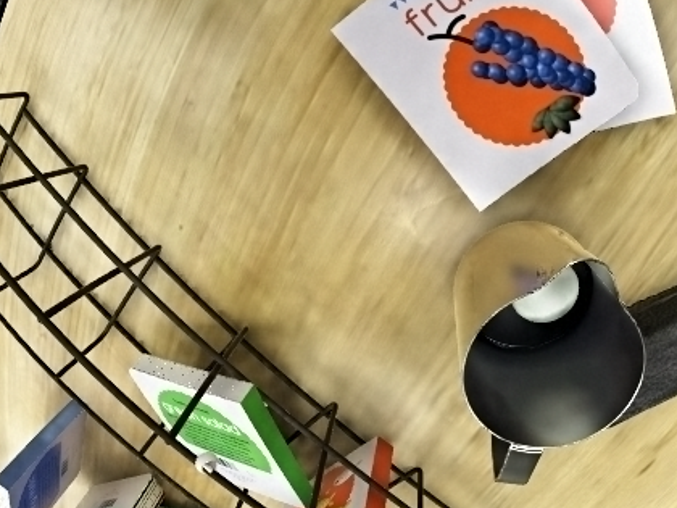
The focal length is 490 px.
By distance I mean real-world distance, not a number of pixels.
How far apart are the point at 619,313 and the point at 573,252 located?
4.9cm

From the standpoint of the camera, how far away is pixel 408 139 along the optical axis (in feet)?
0.740

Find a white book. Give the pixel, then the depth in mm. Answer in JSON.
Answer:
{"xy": [484, 97], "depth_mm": 186}

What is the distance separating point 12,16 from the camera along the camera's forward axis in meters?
0.249

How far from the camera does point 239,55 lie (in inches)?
9.05

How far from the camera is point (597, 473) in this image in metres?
0.260

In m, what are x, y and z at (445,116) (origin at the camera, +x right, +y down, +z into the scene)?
(0.042, -0.057, 0.192)

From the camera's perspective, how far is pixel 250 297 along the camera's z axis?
0.269 m

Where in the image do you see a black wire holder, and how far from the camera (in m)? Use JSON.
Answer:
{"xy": [208, 457], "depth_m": 0.168}

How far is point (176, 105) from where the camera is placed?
0.244 metres

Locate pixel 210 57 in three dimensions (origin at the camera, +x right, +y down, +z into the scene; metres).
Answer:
(-0.068, -0.099, 0.233)

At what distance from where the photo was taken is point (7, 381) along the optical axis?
1.133 feet

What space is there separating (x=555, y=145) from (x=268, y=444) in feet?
0.631

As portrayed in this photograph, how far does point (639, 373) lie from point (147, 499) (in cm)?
33.4

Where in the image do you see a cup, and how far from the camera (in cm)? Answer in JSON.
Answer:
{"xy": [518, 402], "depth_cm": 19.6}

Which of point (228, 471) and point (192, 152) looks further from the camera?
point (228, 471)

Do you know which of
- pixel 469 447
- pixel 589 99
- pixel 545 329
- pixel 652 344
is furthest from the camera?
pixel 469 447

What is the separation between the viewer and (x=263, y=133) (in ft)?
0.785

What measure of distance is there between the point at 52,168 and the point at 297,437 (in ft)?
0.752

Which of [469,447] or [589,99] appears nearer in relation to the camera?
[589,99]
